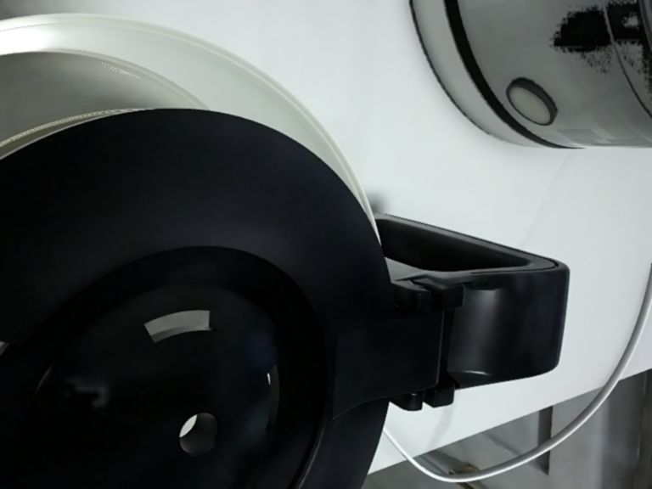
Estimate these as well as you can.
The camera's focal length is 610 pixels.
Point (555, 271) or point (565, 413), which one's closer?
point (555, 271)
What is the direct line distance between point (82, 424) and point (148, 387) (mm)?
9
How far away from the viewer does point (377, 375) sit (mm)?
118
